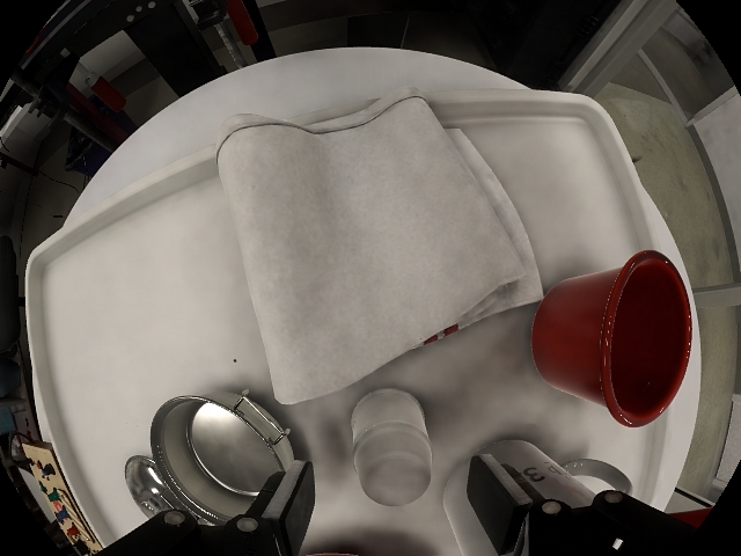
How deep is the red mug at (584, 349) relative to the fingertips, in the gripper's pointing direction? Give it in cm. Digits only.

1.1

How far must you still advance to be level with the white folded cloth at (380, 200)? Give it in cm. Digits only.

4.6

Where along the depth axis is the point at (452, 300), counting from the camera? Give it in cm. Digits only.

14.9

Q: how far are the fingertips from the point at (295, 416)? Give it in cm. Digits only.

9.3

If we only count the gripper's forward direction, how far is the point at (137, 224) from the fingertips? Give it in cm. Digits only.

7.7

